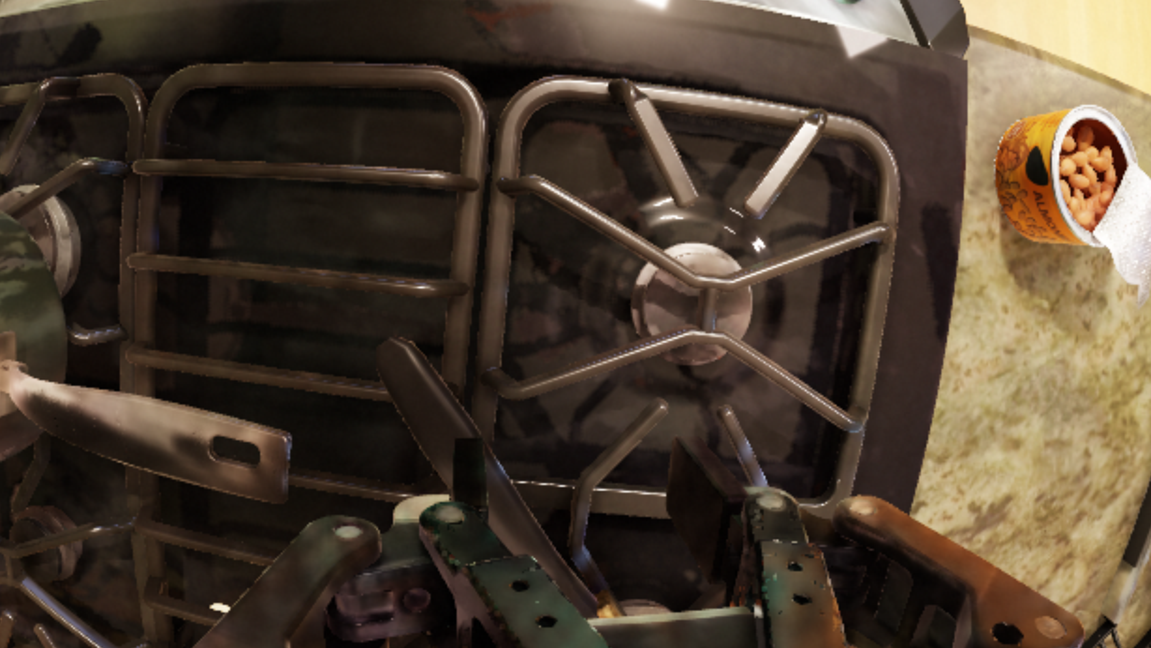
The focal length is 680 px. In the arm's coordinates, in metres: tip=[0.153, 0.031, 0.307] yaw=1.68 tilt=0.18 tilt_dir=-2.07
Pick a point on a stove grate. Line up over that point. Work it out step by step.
Stove grate: at (631, 98)
Going straight down, the gripper lands at: (563, 333)
Gap right in the image ≈ 0.031 m
Gap up in the image ≈ 0.125 m
Image right, in the arm's axes = (cos(yaw), sin(yaw)) = (cos(1.68), sin(1.68)) = (-0.109, 0.994)
Image up, in the arm's axes = (-sin(yaw), cos(yaw)) = (-0.994, -0.109)
Move = gap right × image right + gap up × image up = 0.031 × (-0.109, 0.994) + 0.125 × (-0.994, -0.109) = (-0.128, 0.017) m
Target = tip + move = (0.153, 0.031) + (-0.128, 0.017) = (0.025, 0.048) m
Distance to move = √((-0.128)² + 0.017²) = 0.129 m
Lined up before the move (within 0.02 m)? 0.129 ≥ 0.02, so no
